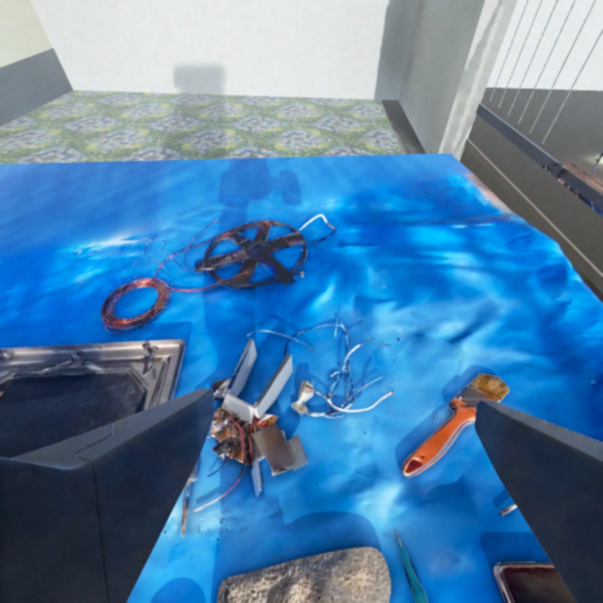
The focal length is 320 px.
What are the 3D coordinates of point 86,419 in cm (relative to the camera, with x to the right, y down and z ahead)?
(-26.3, 14.4, 38.7)

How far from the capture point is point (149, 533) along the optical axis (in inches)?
2.86

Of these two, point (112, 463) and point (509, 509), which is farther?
point (509, 509)

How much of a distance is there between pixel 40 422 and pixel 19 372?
92 millimetres

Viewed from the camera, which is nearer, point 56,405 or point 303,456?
point 303,456

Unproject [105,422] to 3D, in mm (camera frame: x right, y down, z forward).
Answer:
(-237, 147, 384)

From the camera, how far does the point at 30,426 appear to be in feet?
1.253

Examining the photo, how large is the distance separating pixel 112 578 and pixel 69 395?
0.439 metres

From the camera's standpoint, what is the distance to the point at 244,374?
0.412m

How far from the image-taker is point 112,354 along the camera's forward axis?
17.57 inches

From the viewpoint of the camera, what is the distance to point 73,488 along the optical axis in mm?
52

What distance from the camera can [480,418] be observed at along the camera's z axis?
100mm

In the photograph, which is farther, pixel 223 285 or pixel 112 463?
pixel 223 285

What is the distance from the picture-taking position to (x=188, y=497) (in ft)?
1.069

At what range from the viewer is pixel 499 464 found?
0.089 m

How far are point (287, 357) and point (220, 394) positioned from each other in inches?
3.80
